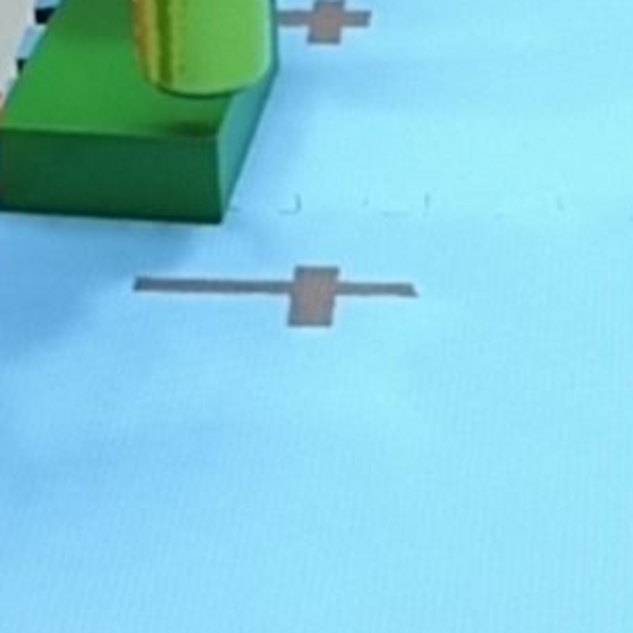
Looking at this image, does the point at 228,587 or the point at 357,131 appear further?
the point at 357,131

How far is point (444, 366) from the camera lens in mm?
1265

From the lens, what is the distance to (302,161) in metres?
1.42

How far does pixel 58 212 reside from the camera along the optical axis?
1.38 meters

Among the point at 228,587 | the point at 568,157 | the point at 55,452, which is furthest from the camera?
the point at 568,157

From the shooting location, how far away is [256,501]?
1185 mm

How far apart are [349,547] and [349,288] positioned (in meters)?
0.19

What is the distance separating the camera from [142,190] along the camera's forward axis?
4.481ft

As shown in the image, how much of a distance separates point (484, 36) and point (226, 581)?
0.47 m

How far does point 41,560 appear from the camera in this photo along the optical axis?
115.5 cm

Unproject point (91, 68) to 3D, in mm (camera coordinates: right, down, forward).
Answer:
(-104, -115, 1407)

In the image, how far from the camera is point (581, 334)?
1.28 meters

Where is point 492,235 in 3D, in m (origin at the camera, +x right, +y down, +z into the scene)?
(0.078, -0.036, 1.356)

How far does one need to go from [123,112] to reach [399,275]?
0.490 ft

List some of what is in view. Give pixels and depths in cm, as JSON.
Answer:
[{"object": "green can", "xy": [182, 34], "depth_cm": 128.4}]

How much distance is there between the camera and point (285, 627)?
1.12 meters

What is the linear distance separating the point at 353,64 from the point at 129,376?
0.30 m

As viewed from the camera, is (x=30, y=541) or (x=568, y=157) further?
(x=568, y=157)
